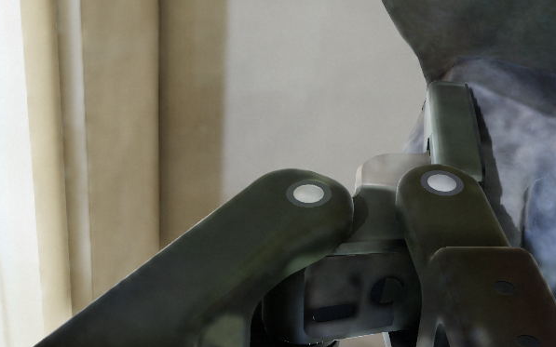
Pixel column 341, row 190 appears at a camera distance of 12 cm.
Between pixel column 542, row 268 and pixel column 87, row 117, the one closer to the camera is pixel column 542, row 268.
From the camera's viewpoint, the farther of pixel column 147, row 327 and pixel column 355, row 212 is pixel column 355, row 212.
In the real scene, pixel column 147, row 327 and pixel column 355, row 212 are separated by 4 cm, point to point.
